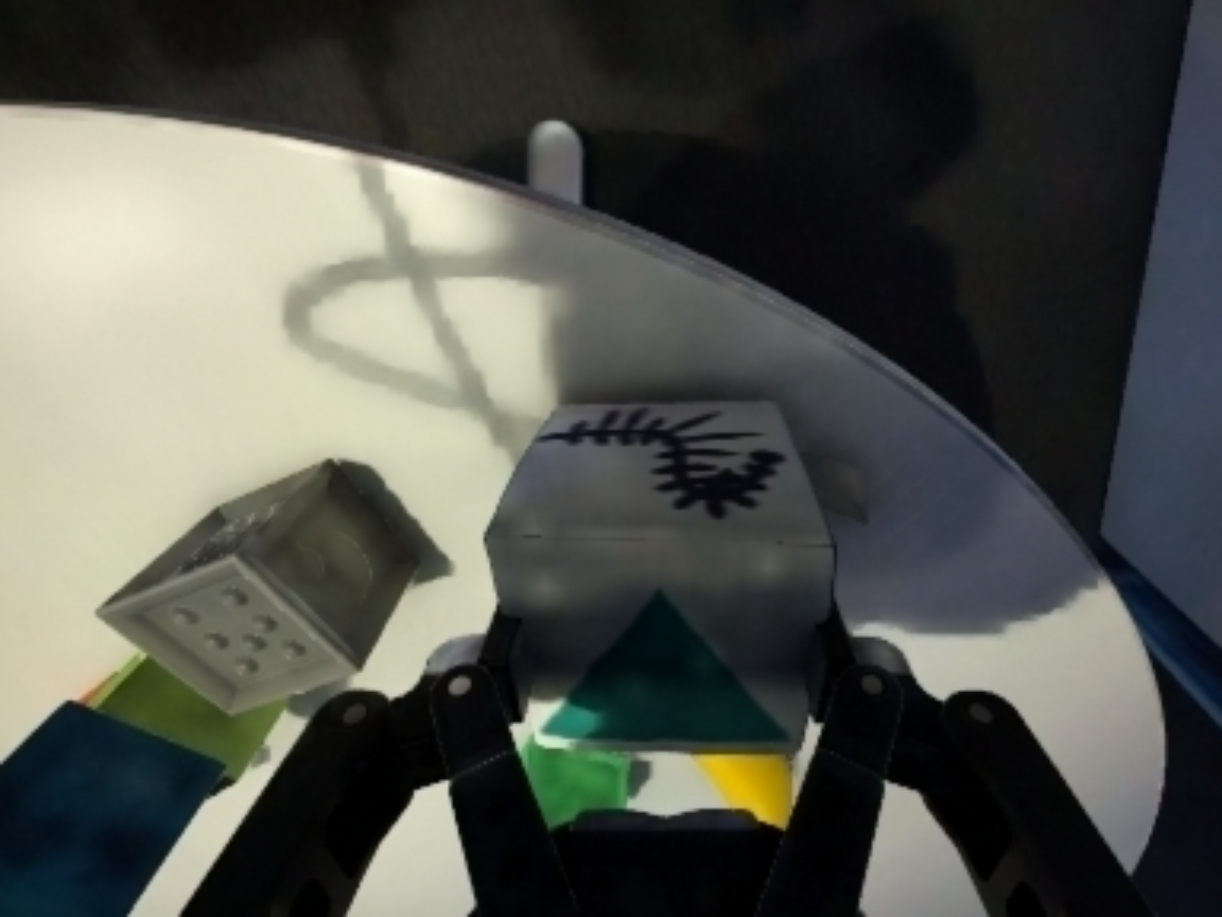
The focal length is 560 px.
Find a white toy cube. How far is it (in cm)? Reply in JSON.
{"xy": [714, 571], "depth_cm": 12.1}
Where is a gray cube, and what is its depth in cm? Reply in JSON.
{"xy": [319, 561], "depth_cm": 18.3}
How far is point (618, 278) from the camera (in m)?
0.169
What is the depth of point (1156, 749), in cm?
29.6
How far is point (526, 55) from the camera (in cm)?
74.3
